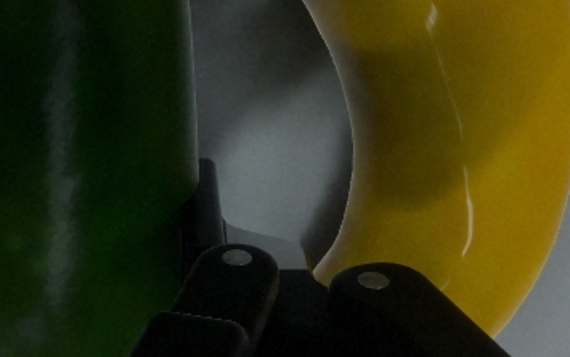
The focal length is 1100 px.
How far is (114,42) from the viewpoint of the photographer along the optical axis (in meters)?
0.151

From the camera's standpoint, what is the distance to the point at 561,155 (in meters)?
0.177

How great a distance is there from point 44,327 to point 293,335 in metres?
0.046

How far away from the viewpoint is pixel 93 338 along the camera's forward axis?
0.577 feet

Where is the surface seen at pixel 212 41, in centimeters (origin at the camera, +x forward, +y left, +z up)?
(19.2, 1.3, 2.4)

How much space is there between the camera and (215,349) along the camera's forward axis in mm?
127

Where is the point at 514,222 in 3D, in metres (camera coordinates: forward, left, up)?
(0.180, -0.036, -0.007)

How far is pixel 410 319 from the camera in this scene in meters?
0.143

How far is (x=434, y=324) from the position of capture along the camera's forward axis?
142mm

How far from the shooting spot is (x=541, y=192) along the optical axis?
0.179 m

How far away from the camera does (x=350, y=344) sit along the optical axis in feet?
0.488

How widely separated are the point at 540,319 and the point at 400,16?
0.103m

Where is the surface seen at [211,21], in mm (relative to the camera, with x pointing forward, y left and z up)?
(190, 13, 27)

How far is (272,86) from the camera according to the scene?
0.198 metres
